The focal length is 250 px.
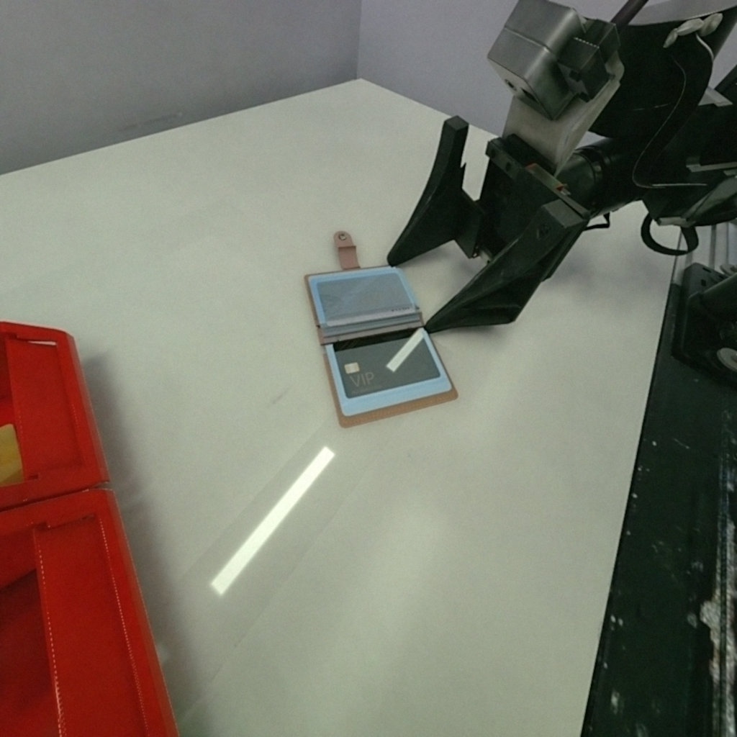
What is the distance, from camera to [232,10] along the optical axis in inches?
15.79

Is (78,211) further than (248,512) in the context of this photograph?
Yes

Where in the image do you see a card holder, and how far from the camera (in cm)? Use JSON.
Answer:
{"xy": [405, 376], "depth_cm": 21.6}

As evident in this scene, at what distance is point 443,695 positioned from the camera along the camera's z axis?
0.438ft

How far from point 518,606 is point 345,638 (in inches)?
4.17

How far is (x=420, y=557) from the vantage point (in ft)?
0.529

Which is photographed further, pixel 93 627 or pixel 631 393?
pixel 631 393

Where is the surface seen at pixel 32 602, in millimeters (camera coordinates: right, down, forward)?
(-177, 123, 132)

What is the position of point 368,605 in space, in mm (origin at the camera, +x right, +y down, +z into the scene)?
(0, 139, 148)

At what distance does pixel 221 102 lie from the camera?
1.523 feet

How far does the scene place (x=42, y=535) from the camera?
0.112 metres

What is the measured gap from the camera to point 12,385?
139 mm

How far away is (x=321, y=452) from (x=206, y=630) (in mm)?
107

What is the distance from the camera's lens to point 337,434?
192 millimetres

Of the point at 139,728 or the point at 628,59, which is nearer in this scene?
the point at 139,728

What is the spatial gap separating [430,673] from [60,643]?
0.554 ft

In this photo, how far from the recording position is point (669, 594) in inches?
6.53

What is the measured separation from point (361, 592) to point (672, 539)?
0.227m
